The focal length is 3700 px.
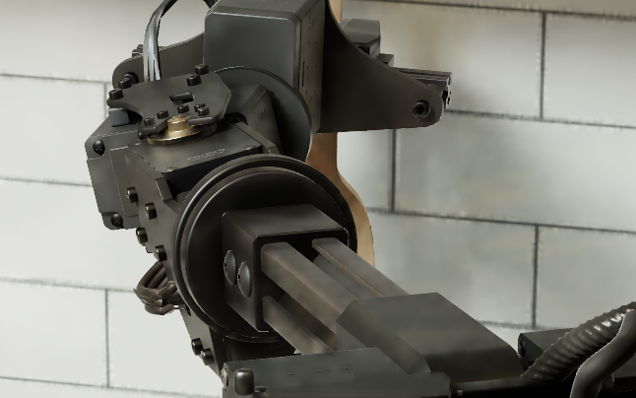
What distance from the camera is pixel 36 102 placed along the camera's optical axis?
4.110 ft

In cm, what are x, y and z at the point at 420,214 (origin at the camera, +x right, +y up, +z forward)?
(3.4, -0.5, 123.7)

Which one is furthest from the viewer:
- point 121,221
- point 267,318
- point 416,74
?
point 416,74

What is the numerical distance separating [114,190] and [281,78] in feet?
0.198

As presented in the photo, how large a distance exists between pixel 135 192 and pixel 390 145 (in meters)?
0.235

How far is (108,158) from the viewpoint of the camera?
41.42 inches

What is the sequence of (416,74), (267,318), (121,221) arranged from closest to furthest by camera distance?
(267,318), (121,221), (416,74)

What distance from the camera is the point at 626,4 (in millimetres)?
1196

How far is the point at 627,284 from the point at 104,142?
0.246 m

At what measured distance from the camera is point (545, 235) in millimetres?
1230

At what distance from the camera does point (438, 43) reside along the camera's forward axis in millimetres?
1214

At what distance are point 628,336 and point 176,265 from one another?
23.6 cm

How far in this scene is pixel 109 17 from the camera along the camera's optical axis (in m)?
1.236

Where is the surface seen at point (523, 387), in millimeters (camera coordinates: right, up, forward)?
(41, -38, 746)

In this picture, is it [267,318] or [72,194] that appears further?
[72,194]

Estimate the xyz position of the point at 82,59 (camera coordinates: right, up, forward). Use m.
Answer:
(-0.079, 0.047, 1.244)

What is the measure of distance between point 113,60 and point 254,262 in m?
0.343

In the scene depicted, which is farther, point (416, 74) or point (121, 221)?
point (416, 74)

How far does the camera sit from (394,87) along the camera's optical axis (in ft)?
3.648

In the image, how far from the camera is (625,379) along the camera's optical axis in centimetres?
74.3

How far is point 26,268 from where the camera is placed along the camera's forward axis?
1276 mm

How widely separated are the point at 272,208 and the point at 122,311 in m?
0.342

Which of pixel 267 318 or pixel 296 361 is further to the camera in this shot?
pixel 267 318
